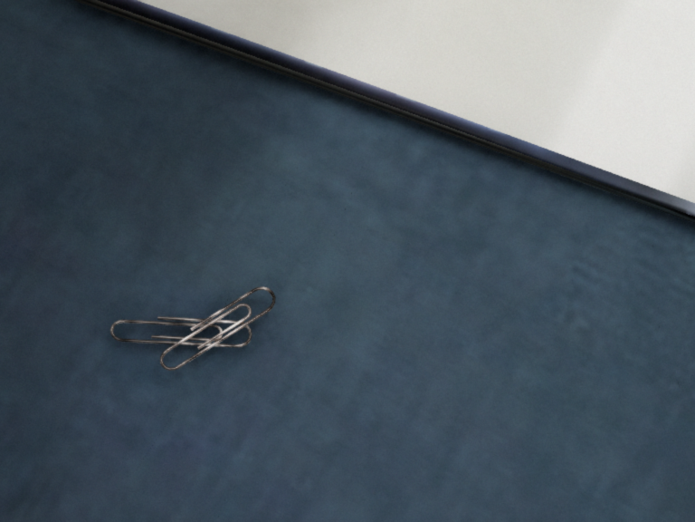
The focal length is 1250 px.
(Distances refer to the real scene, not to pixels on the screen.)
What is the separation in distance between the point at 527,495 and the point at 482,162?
9.2cm

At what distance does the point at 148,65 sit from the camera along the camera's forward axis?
341 mm

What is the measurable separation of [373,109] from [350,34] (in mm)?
22

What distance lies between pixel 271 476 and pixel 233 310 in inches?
1.67

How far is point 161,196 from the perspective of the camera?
0.328 m

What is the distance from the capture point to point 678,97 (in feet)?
1.168

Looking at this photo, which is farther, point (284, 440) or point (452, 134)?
point (452, 134)

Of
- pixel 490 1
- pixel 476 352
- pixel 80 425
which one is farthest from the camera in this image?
pixel 490 1

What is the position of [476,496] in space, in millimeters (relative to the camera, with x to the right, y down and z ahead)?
(32, 59, 311)

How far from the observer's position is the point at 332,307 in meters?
0.324

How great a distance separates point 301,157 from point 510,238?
0.061 m

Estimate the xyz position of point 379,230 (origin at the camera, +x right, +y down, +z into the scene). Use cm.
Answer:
(0.9, -0.8, 33.4)

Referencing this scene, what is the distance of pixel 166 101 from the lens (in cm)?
33.8

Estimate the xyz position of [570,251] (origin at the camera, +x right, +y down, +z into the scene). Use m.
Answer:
(0.061, -0.003, 0.340)

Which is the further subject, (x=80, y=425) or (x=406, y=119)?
(x=406, y=119)

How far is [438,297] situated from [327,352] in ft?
0.111

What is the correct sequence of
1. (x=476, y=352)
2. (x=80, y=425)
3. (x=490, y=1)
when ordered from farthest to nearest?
(x=490, y=1), (x=476, y=352), (x=80, y=425)

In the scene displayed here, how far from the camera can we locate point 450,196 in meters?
0.340

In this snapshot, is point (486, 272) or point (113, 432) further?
point (486, 272)

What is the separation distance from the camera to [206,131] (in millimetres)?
336

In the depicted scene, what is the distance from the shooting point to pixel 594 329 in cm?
33.2

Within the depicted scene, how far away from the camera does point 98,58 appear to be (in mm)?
340

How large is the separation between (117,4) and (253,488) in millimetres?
136
